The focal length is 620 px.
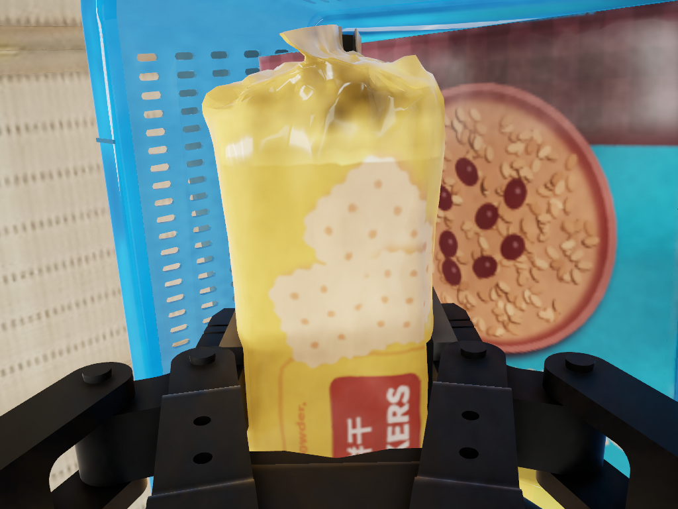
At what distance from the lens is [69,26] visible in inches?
32.42

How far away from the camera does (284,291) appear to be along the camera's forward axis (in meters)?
0.12

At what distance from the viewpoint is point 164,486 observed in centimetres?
7.4

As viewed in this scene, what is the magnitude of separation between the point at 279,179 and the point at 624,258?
113 millimetres

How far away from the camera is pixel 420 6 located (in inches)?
10.00

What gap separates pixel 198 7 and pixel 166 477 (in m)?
0.23

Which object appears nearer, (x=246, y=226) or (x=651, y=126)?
(x=246, y=226)

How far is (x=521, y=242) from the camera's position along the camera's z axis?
19.5 cm

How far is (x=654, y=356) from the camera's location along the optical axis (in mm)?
176

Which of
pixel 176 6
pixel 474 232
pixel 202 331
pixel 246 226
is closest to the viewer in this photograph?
pixel 246 226

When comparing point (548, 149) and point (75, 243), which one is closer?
point (548, 149)

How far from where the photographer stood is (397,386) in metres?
0.12

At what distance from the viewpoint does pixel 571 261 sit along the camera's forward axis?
0.608 feet

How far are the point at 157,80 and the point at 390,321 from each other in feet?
0.60

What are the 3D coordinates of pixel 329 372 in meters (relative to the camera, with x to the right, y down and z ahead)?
(-0.002, 0.023, 0.122)

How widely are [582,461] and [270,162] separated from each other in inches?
3.04

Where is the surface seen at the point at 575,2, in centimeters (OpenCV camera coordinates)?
(8.3, -8.8, 21.6)

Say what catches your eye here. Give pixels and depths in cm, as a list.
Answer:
- yellow snack pack (355,254): 11.5 cm
